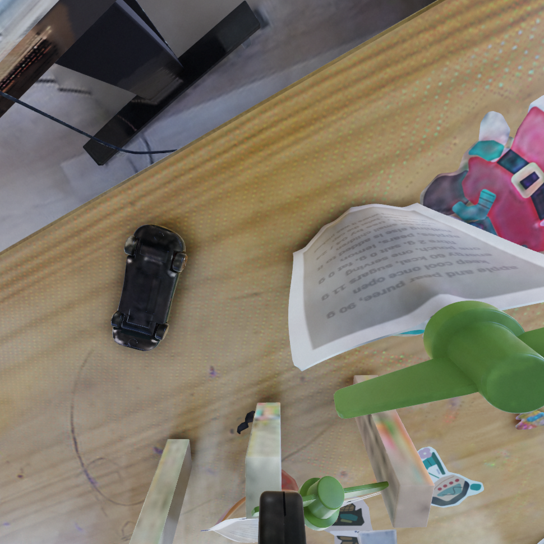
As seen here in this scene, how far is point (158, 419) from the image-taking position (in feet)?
0.741

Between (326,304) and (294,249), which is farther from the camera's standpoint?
(294,249)

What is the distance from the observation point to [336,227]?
16.1 cm

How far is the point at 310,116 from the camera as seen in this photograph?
0.164 m

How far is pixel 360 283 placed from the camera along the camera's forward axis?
0.354 ft

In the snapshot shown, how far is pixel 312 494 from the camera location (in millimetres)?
143

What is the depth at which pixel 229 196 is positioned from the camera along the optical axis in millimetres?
177

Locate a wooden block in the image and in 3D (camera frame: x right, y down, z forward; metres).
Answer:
[389, 434], at (0.057, 0.079, 0.166)

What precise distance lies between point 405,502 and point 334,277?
4.07 inches

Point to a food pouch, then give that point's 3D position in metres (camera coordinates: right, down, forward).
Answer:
(426, 256), at (0.050, -0.005, 0.110)

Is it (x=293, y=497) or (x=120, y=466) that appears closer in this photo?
(x=293, y=497)

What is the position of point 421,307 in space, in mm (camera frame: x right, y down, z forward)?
(38, 9, 86)

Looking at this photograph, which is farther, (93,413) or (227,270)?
(93,413)

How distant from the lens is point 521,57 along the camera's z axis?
0.508 ft

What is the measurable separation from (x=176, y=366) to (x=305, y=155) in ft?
0.480

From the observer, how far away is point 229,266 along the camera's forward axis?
0.190 meters

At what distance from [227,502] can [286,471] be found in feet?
0.172

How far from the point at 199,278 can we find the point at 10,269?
0.107m

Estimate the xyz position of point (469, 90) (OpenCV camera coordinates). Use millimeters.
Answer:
(93, -86, 160)
